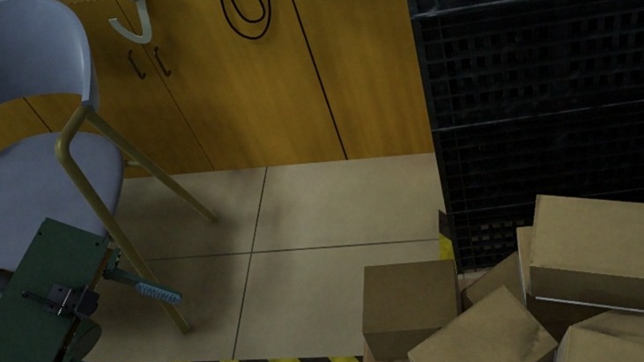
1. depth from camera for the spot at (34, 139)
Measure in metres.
1.76m
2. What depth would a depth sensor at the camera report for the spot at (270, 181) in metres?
2.07m
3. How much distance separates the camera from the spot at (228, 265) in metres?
1.92m
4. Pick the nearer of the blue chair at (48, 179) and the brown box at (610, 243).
the brown box
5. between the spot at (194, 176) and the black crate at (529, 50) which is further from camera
the spot at (194, 176)
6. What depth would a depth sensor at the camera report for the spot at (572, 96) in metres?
1.21m
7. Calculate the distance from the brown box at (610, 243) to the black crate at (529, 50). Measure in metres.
0.80m
